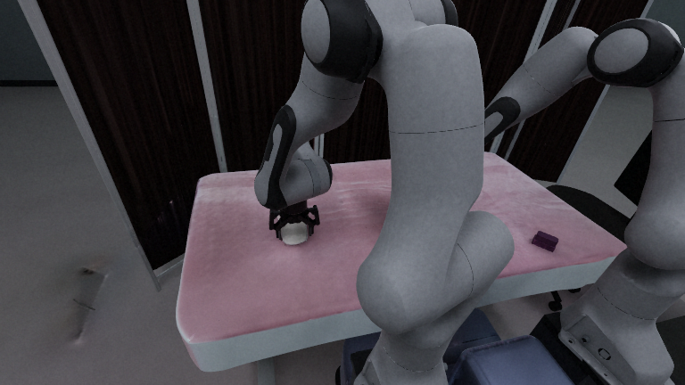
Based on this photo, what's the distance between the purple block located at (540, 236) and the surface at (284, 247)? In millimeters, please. ~805mm.
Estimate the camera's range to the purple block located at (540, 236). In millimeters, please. ~966mm.
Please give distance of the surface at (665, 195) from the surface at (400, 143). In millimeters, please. ~502mm.
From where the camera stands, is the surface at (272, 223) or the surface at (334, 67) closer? The surface at (334, 67).
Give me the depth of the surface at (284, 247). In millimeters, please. ~904mm.
